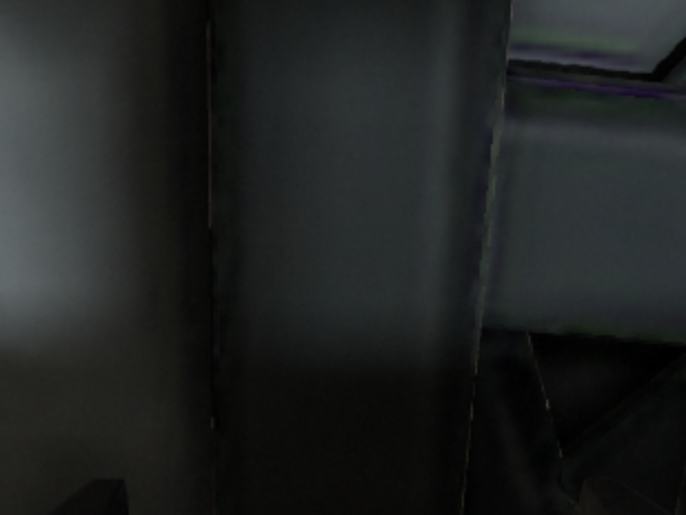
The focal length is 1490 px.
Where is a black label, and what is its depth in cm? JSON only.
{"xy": [349, 460], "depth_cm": 13.6}
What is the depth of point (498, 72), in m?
0.12
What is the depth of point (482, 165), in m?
0.12
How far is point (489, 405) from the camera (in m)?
0.14
